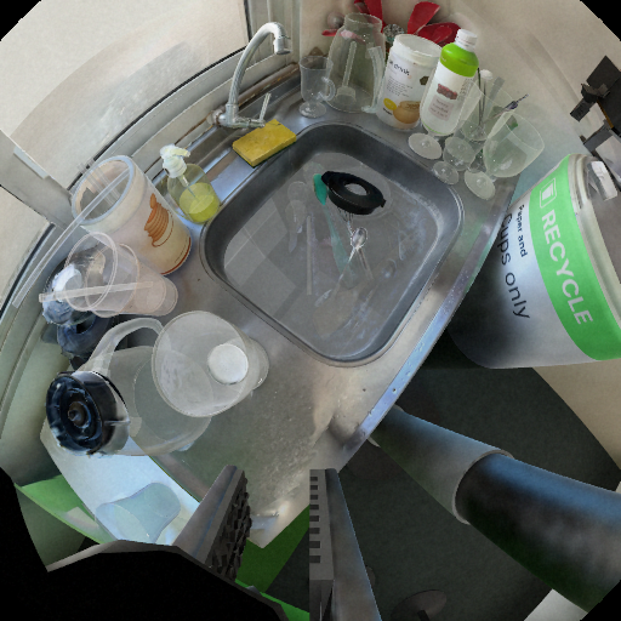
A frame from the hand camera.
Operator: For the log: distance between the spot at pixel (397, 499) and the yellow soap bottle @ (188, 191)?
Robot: Approx. 150.8 centimeters.
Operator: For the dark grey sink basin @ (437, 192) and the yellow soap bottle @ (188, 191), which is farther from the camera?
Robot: The dark grey sink basin.
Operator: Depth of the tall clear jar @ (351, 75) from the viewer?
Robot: Approx. 41.0 centimeters.
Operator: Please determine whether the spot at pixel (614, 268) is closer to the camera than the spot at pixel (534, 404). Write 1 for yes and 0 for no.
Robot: 1
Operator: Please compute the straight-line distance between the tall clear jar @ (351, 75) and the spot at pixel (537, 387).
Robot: Approx. 181.1 centimeters.
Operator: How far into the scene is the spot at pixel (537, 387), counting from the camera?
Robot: Approx. 128.2 centimeters.
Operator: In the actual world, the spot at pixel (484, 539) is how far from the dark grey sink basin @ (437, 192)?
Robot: Approx. 190.9 centimeters.
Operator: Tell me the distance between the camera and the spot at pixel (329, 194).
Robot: Approx. 54.0 centimeters.
